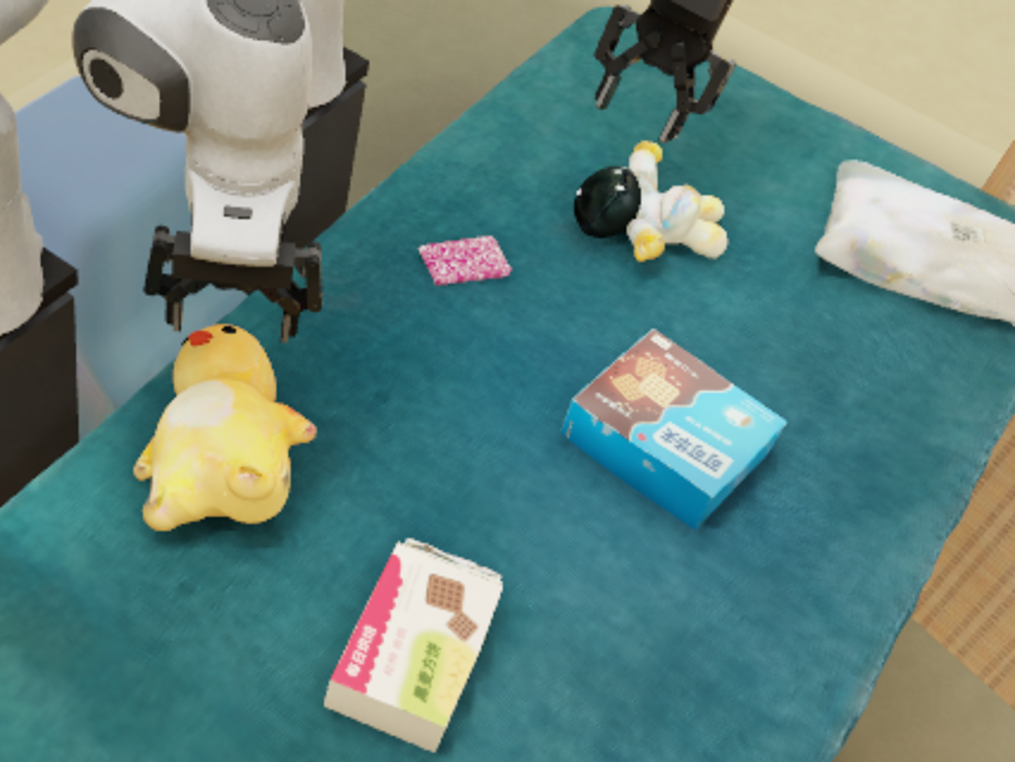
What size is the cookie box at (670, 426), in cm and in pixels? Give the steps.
True size ≈ 17.0 cm
Edges: (598, 376), (743, 478)
Size in pixels = √((743 - 598)² + (478 - 376)²) = 177 px
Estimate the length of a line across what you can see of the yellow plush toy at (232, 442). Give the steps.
True size ≈ 12.1 cm
Edges: (162, 415), (290, 464)
Size in pixels = √((290 - 162)² + (464 - 415)²) = 137 px
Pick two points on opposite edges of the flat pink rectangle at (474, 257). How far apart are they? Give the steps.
True size ≈ 8.6 cm
Edges: (428, 264), (502, 253)
Size in pixels = √((502 - 428)² + (264 - 253)²) = 75 px
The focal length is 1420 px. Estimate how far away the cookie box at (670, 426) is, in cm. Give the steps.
Depth = focal length · true size / size in pixels = 1420 · 17.0 / 177 = 136.4 cm
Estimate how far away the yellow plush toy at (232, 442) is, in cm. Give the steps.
Depth = focal length · true size / size in pixels = 1420 · 12.1 / 137 = 125.4 cm
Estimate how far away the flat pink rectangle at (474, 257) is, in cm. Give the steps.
Depth = focal length · true size / size in pixels = 1420 · 8.6 / 75 = 162.8 cm
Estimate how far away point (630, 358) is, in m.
1.420
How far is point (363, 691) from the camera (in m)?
1.140
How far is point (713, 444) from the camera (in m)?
1.362
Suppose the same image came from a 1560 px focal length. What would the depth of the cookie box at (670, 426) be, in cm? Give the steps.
Depth = focal length · true size / size in pixels = 1560 · 17.0 / 177 = 149.8 cm
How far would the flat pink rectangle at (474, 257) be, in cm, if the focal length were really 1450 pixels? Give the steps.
Depth = focal length · true size / size in pixels = 1450 · 8.6 / 75 = 166.3 cm
